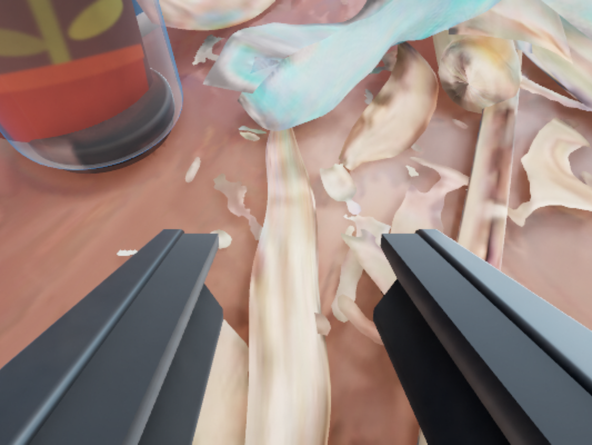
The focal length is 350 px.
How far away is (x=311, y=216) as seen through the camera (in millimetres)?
108

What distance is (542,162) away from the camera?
0.420 feet

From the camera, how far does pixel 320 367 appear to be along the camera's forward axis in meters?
0.083

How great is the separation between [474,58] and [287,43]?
6.5 centimetres

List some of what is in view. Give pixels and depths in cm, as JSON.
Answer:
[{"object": "husk scrap", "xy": [554, 154], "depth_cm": 13.0}, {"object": "long narrow husk strip", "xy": [290, 303], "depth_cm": 8.9}, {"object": "light blue ribbon", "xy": [262, 71], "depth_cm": 10.3}, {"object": "thin pale stick", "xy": [502, 116], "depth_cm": 12.7}]

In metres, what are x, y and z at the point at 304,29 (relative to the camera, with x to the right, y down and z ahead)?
(0.003, -0.077, 0.139)

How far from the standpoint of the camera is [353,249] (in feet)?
0.329

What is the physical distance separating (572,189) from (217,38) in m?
0.160

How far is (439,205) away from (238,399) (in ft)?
0.270

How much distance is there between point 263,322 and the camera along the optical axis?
8.5cm

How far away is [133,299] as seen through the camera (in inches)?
1.89

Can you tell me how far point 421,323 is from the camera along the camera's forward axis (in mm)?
65

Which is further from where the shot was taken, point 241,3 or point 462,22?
point 241,3

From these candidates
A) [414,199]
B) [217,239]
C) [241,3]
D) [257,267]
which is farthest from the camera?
[241,3]

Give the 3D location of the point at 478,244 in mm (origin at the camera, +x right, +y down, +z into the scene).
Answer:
(50, 6, 99)

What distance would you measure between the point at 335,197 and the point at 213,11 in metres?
0.126

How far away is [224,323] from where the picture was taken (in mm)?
88
